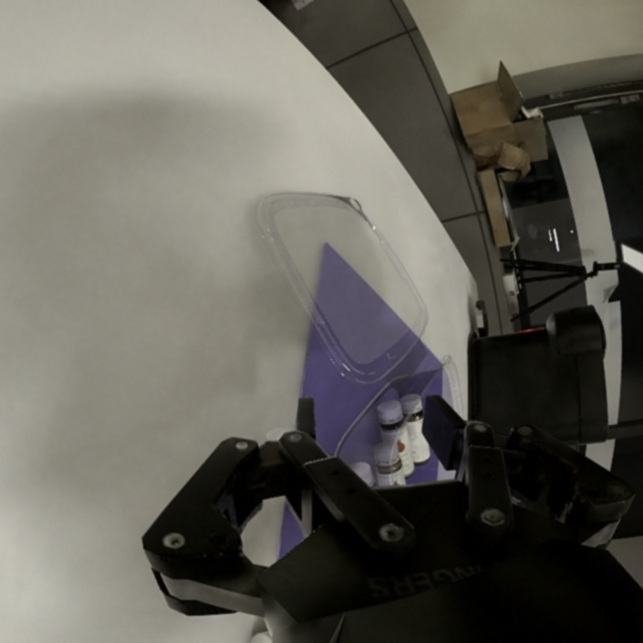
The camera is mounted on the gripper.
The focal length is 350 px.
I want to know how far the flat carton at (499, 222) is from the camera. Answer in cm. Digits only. 124.9
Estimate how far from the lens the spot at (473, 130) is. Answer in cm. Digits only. 111.9
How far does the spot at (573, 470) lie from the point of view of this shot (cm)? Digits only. 8.5
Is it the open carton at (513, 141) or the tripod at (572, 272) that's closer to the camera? open carton
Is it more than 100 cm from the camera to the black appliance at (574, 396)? nope
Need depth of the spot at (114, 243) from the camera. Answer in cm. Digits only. 13.3
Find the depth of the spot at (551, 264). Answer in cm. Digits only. 130.9
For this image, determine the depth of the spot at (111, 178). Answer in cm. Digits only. 13.2
